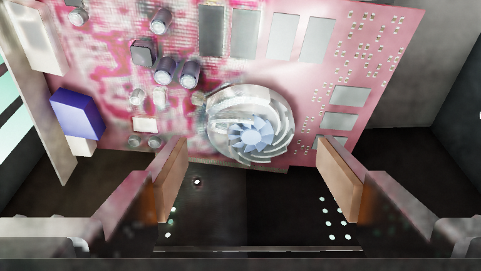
<question>Please find the distance between the spot at column 14, row 115 and the gripper's fingertips. Answer in centimeters.</question>
<answer>Roughly 19.4 centimetres.</answer>
<question>Does the ray from the fingers go within 4.8 centimetres of the spot at column 246, row 74? Reply YES or NO.</question>
<answer>YES.</answer>
<question>In the photo, does the spot at column 465, row 128 appear to the left of the hand? Reply YES or NO.</question>
<answer>NO.</answer>
<question>gripper pushed 2 centimetres where it points... still short of the spot at column 465, row 128? Reply YES or NO.</question>
<answer>YES.</answer>
<question>what depth is the spot at column 246, row 74 at
Answer in centimeters.</question>
<answer>Roughly 13.3 centimetres.</answer>
